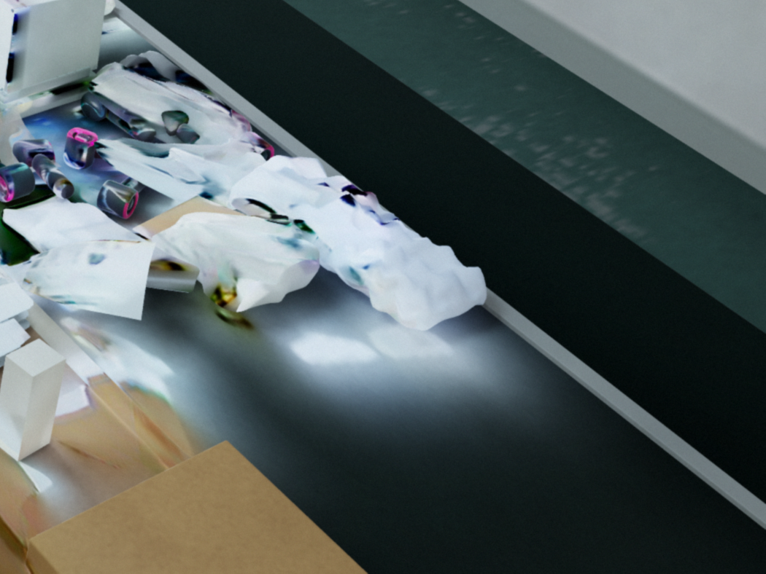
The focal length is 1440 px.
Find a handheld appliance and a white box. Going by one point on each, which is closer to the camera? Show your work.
Handheld appliance: pixel (21, 178), depth ≈ 245.3 cm
White box: pixel (24, 381), depth ≈ 190.4 cm
Depths: 190.4 < 245.3
Closer: white box
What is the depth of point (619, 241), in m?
2.81
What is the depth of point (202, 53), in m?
3.04
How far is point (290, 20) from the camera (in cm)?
325.2
